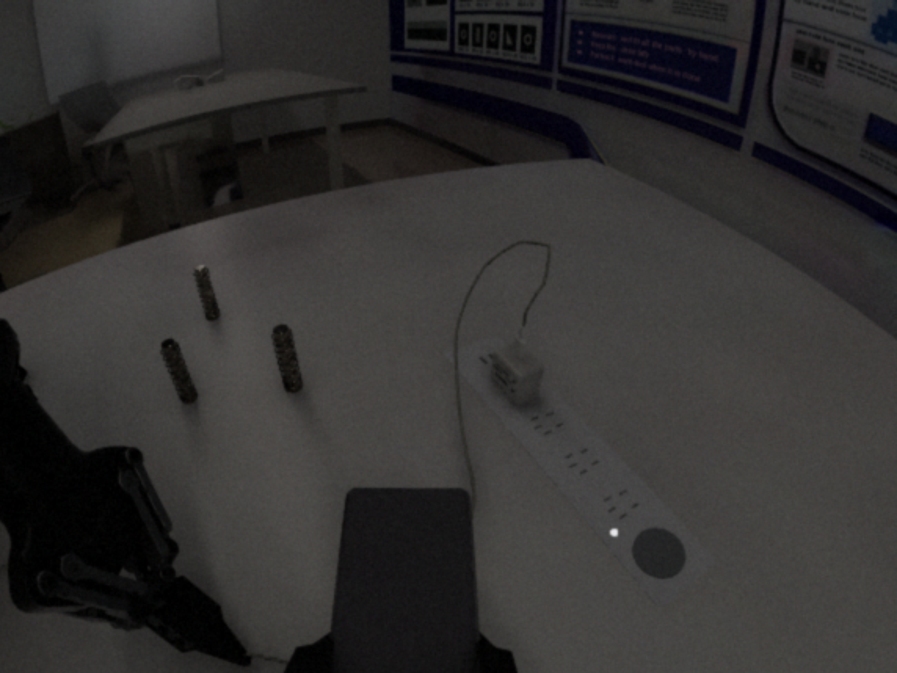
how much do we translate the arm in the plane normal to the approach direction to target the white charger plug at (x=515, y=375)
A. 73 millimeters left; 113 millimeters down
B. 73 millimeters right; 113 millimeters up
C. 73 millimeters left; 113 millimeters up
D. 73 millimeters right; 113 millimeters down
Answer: B
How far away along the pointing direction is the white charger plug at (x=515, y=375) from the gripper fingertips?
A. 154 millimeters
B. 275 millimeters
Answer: A
